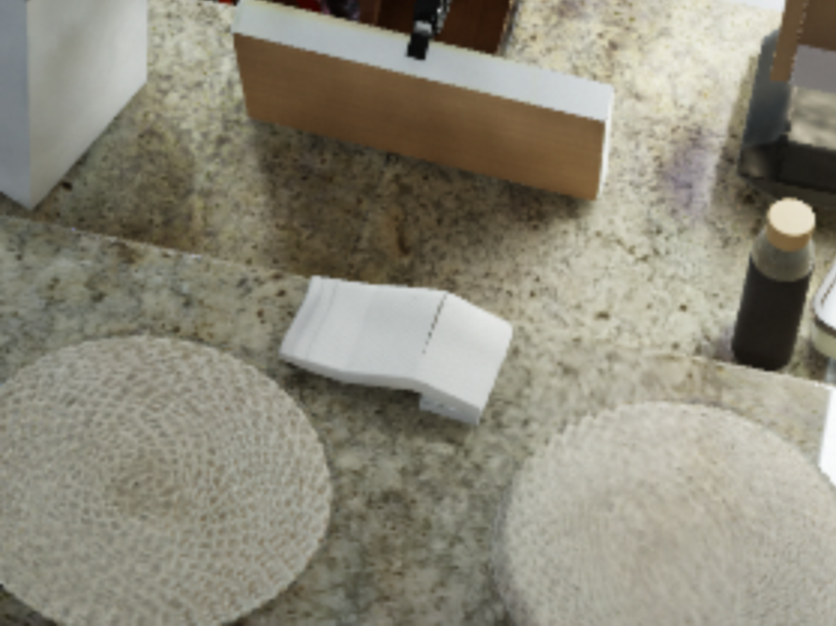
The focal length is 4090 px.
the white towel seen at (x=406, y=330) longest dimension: 0.22 metres
